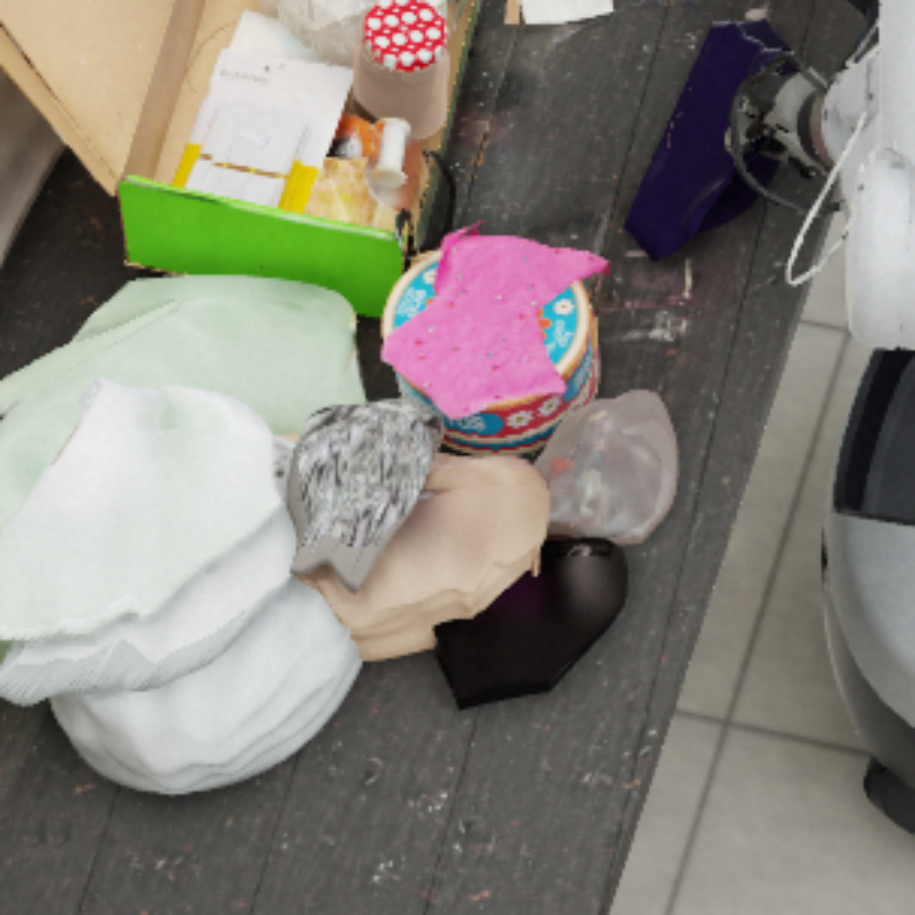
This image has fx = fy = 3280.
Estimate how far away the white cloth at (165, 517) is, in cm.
203.1
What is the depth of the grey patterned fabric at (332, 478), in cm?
205.3
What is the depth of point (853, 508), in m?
2.743
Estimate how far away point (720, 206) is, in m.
2.303
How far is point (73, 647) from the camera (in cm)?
201.8
